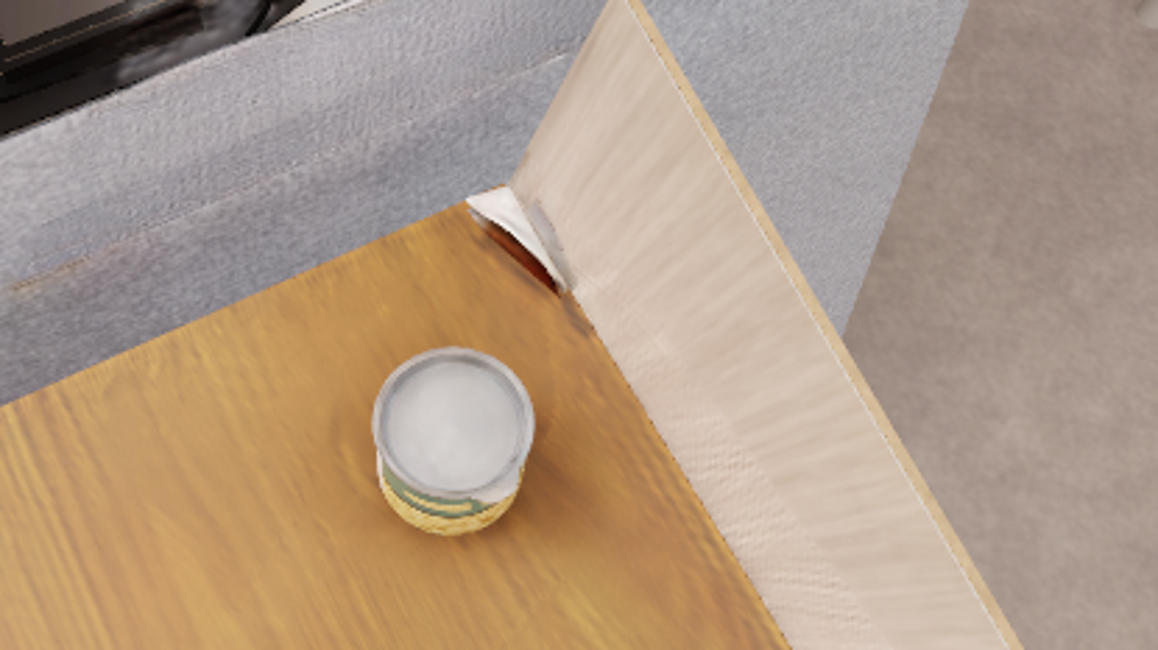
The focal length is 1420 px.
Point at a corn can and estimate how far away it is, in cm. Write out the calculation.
Location: (403, 497)
Opposite edges: (382, 487), (501, 516)
Size in pixels = √((501 - 382)² + (516 - 487)²) = 122 px
True size ≈ 5.3 cm
Distance from the camera = focal length · true size / size in pixels = 1420 · 5.3 / 122 = 61.7 cm
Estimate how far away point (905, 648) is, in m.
0.505
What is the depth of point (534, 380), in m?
0.657
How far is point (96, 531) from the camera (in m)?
0.614
